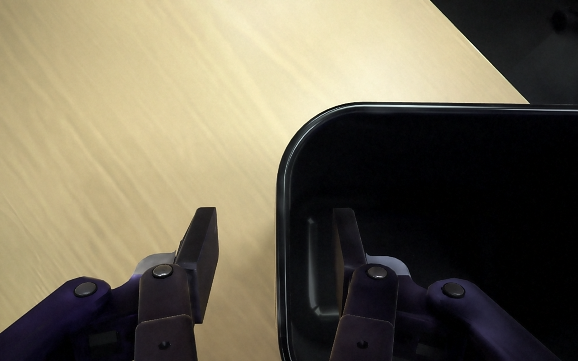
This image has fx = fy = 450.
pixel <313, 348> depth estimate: 27.7 cm
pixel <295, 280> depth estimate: 32.0 cm
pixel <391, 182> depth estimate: 30.7 cm
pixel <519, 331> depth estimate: 9.9 cm
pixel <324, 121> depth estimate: 18.3 cm
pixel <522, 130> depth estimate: 20.8 cm
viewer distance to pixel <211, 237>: 15.1 cm
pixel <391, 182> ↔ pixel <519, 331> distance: 21.1 cm
